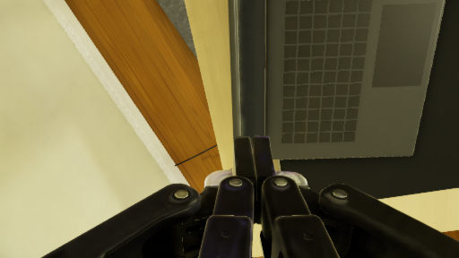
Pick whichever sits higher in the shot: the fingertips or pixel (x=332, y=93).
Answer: Pixel (x=332, y=93).
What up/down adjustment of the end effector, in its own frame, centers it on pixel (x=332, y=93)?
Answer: Down: 7.6 centimeters.
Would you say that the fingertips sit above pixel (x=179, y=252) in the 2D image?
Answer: Yes.
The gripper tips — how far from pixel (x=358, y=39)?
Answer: Around 35.7 centimeters.
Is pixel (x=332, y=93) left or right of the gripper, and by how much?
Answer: Right: 13.7 centimeters.
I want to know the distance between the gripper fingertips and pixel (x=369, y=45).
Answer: Around 36.6 centimeters.
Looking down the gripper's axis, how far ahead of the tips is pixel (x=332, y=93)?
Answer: Around 31.9 centimeters.
